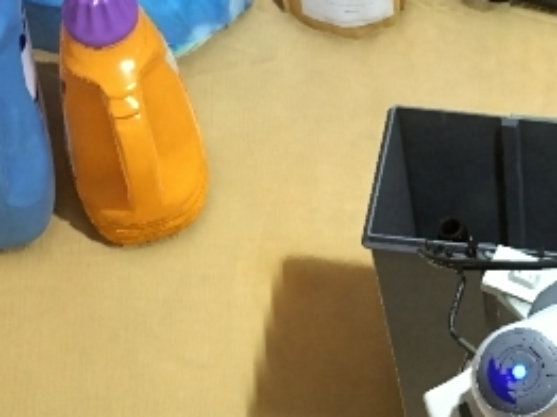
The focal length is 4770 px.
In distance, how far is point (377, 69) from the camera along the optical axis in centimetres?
465.6

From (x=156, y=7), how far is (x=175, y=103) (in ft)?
0.52

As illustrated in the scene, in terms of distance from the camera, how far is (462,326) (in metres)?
4.24

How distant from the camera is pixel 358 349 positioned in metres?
4.48

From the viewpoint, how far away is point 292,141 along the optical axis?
461.8 centimetres

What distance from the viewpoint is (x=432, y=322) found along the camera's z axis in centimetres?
423.8

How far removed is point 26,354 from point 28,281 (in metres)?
0.08

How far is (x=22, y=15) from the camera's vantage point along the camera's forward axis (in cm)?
448.6

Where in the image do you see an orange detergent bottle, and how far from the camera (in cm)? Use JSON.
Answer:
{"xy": [111, 109], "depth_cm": 441.0}

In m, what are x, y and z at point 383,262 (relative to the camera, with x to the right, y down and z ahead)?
(0.092, 0.047, 4.162)

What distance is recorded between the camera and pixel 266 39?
15.376 feet

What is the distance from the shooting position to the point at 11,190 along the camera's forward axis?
4.48 m

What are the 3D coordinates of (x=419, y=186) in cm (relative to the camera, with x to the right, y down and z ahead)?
(12.7, -2.0, 429.1)
